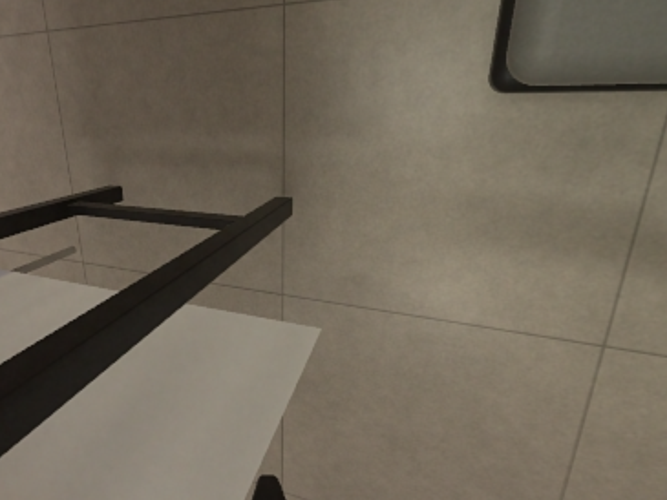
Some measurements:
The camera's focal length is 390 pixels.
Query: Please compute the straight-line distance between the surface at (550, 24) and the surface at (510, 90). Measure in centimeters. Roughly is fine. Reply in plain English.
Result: It's about 12 cm.
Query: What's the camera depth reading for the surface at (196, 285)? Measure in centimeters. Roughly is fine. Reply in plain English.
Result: About 46 cm from the camera.
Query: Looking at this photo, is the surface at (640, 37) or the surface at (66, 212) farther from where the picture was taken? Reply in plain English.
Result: It would be the surface at (66, 212).
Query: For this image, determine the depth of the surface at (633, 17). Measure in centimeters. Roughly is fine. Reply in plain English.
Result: I'd say 48 cm.
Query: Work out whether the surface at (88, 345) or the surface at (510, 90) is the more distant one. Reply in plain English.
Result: That's the surface at (510, 90).
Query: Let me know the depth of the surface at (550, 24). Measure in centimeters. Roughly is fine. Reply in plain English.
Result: About 49 cm from the camera.
